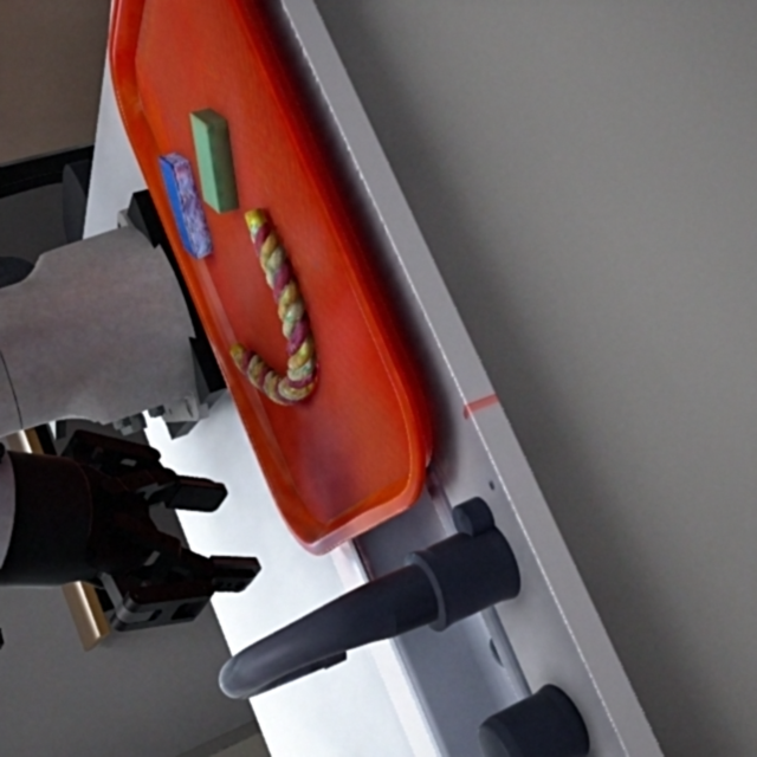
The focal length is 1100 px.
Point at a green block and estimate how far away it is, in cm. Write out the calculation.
Location: (212, 153)
Edges: (207, 109), (223, 212)
Apparent span = sqrt((223 - 207)^2 + (212 - 109)^2) = 104 px
Real span: about 6.6 cm
Depth = focal length * real span / apparent span = 1100 * 6.6 / 104 = 69.8 cm
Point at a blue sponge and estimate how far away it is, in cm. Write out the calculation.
Location: (183, 201)
Edges: (172, 153), (201, 257)
Apparent span = sqrt((201 - 172)^2 + (257 - 153)^2) = 108 px
Real span: about 7.7 cm
Depth = focal length * real span / apparent span = 1100 * 7.7 / 108 = 78.4 cm
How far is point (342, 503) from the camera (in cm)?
71.6
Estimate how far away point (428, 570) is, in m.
0.521
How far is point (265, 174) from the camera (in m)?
0.651
